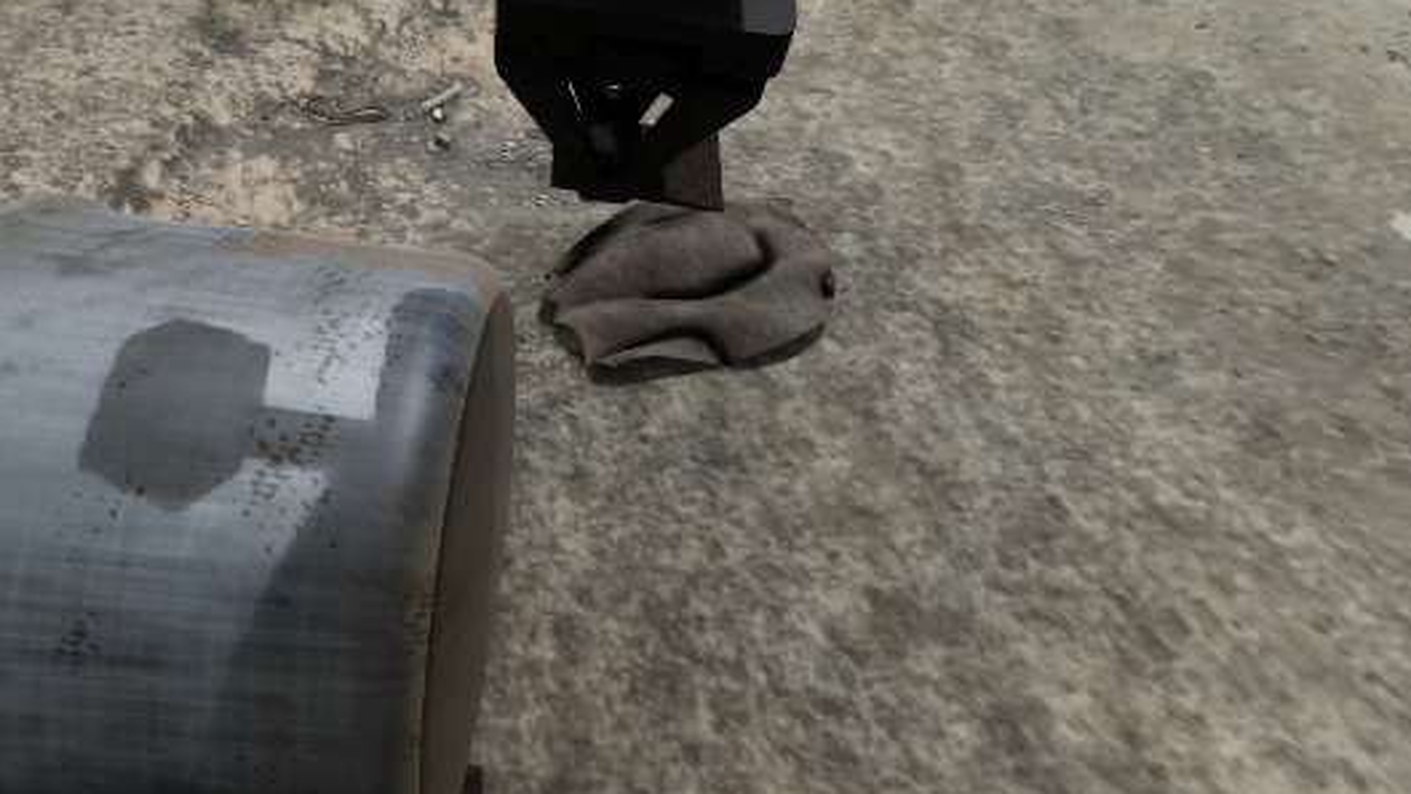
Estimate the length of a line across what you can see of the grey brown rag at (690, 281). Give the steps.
True size ~ 19.9 cm
Opposite edges: (545, 285), (836, 279)
Size in the image = sqrt((836 - 545)**2 + (285 - 279)**2) = 291 px
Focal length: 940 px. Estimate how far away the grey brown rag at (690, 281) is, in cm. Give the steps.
Depth = focal length * true size / size in the image = 940 * 19.9 / 291 = 64.3 cm
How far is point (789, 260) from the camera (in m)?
0.641
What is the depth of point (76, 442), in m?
0.268
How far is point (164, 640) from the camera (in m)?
0.257
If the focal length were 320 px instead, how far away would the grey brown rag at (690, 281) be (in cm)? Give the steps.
Depth = focal length * true size / size in the image = 320 * 19.9 / 291 = 21.9 cm
